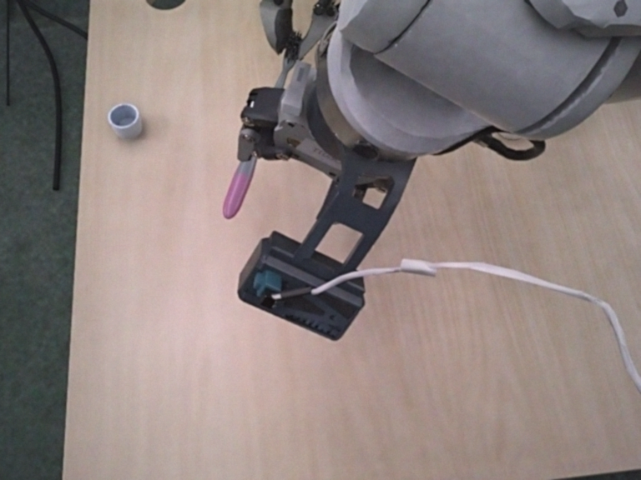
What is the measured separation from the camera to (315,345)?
55.8cm

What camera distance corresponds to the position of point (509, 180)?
634 mm

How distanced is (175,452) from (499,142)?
348mm

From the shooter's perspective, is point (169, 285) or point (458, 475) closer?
point (458, 475)

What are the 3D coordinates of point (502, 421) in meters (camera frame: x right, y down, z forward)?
(0.148, 0.148, 0.533)

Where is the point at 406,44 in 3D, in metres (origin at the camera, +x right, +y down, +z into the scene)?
(0.031, -0.070, 0.235)

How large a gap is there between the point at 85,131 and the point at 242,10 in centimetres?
22.1

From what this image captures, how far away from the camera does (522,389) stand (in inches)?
21.45

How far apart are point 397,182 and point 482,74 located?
4.24 inches

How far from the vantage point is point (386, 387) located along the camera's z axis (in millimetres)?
544

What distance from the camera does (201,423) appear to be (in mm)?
528

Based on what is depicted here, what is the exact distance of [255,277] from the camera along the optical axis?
0.346 meters

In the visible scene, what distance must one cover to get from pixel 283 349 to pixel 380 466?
0.123 metres

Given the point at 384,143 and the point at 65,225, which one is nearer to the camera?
the point at 384,143

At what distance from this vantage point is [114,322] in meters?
0.564

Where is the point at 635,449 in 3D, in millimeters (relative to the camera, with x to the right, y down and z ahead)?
(253, 168, 525)

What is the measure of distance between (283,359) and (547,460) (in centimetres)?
22.7

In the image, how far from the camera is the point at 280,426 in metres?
0.528

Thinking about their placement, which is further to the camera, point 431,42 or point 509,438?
point 509,438

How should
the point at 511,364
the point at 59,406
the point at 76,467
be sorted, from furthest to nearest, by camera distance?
the point at 59,406
the point at 511,364
the point at 76,467

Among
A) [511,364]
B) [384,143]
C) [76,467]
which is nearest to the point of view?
[384,143]

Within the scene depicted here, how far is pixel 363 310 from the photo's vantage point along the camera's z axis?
1.880 ft

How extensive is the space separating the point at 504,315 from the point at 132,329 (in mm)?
323
